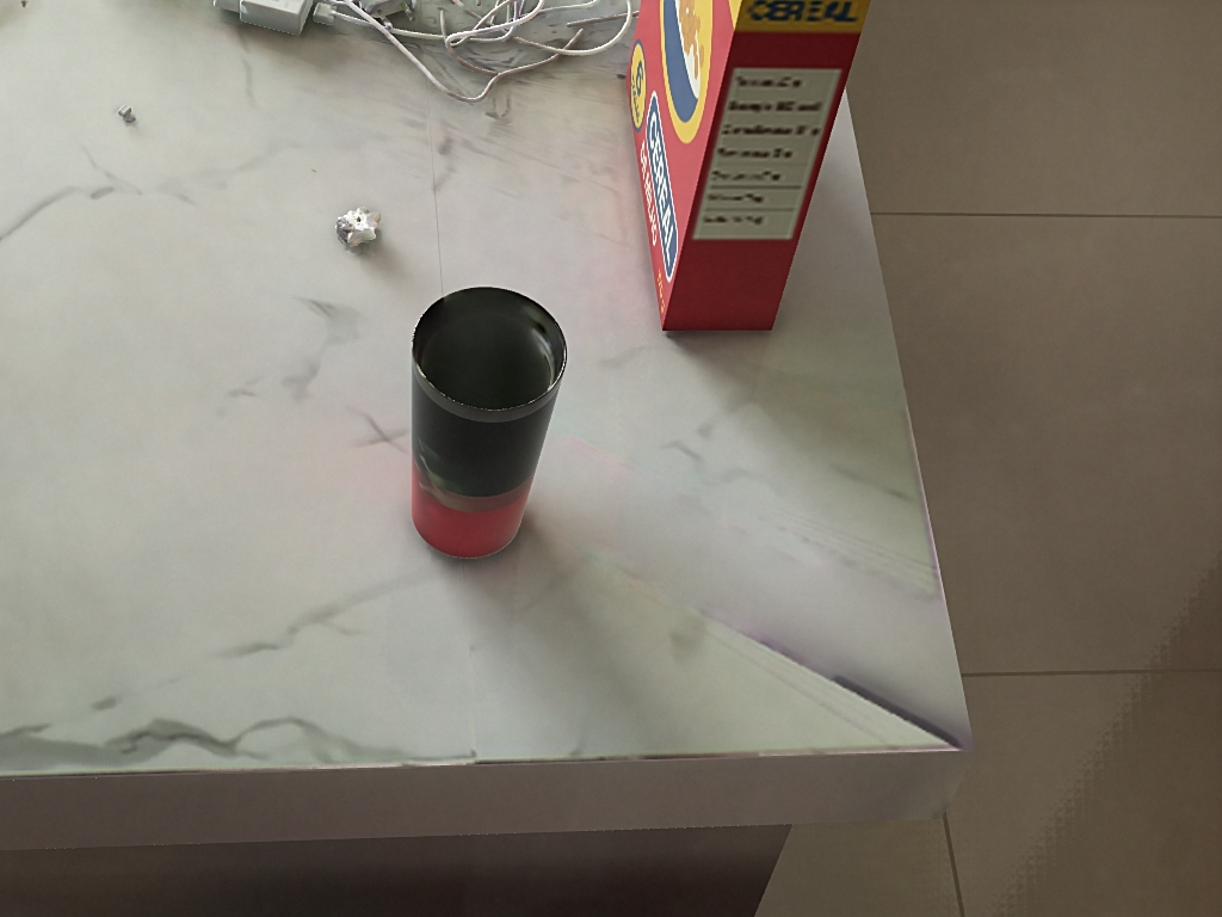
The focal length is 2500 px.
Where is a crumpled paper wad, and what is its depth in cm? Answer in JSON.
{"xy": [351, 235], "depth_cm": 159.2}
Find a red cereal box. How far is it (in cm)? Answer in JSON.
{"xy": [718, 191], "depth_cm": 148.1}
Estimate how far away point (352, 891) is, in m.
1.667
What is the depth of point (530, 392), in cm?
142.4
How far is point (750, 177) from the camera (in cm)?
147.3
